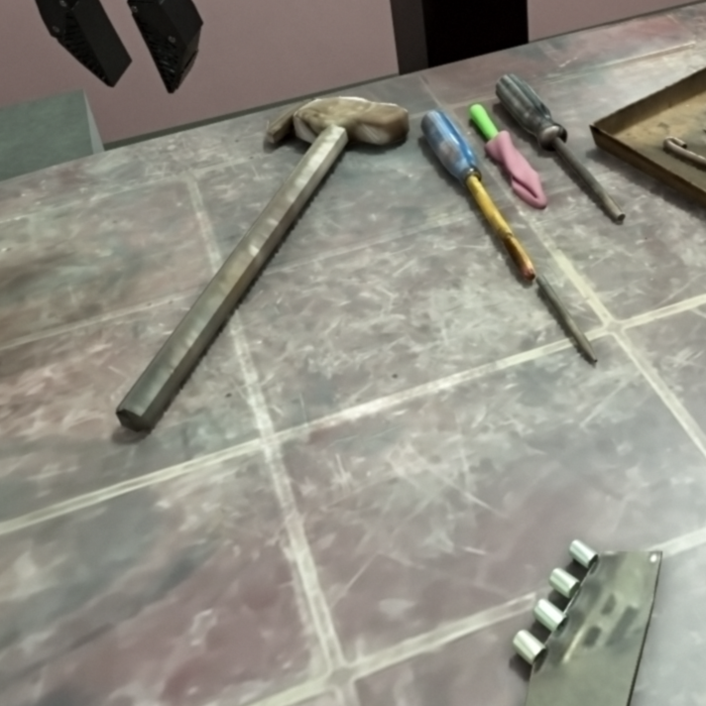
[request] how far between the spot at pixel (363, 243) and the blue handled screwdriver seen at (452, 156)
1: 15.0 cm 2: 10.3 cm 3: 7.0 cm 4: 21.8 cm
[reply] 2: 10.3 cm
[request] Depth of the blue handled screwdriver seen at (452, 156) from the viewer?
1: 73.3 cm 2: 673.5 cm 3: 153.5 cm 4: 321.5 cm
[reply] 1: 73.3 cm
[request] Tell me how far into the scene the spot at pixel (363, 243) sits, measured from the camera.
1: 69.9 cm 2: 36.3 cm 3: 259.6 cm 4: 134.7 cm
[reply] 1: 69.9 cm
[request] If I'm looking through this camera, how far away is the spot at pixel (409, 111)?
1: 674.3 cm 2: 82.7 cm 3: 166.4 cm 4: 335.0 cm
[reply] 2: 82.7 cm
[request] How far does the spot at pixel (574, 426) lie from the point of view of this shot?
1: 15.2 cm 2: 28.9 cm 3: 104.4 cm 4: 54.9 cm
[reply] 4: 54.9 cm
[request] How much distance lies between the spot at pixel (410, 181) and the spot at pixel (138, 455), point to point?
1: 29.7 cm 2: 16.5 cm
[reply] 1: 29.7 cm
